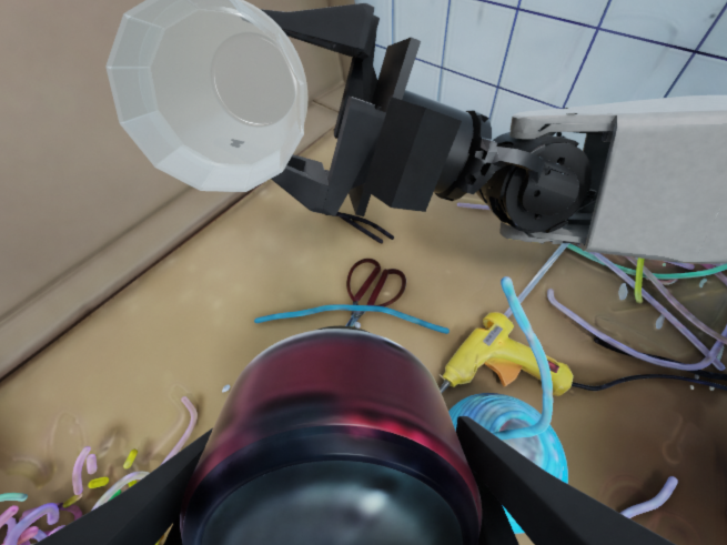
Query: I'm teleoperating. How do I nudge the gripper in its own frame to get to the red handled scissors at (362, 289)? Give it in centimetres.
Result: right 1.9 centimetres, down 8.3 centimetres, forward 33.4 centimetres
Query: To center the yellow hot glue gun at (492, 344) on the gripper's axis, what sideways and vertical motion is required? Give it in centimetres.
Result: right 15.7 centimetres, down 11.6 centimetres
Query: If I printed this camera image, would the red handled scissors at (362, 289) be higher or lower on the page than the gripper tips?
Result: higher
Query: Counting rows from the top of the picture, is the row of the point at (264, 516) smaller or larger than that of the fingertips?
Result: larger
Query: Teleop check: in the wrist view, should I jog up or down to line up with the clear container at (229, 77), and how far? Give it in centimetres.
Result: up 10.9 centimetres
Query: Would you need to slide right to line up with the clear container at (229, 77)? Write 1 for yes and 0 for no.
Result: 0
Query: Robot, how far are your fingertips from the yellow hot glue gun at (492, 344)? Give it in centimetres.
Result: 31.6 centimetres
